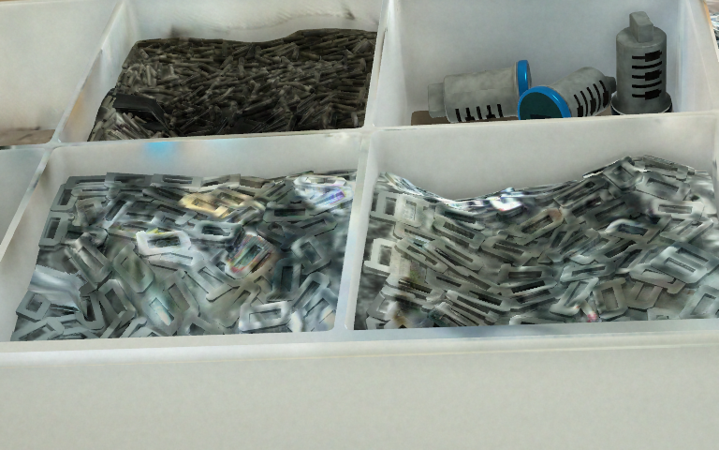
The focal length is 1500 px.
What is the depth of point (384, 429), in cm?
29.5
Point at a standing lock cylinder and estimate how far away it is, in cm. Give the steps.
Pixel: (631, 56)
Edge pixels: (616, 63), (666, 63)
Apparent size = 666 - 616 = 50 px
Real size ≈ 1.3 cm
Distance = focal length * real size / apparent size = 1500 * 1.3 / 50 = 39.0 cm
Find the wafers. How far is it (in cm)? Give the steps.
Pixel: (147, 276)
Edge pixels: (54, 312), (301, 228)
Apparent size = sqrt((301 - 54)^2 + (312 - 228)^2) = 261 px
Real size ≈ 5.7 cm
Distance = focal length * real size / apparent size = 1500 * 5.7 / 261 = 32.8 cm
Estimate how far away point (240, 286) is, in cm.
32.3
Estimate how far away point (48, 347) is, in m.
0.29
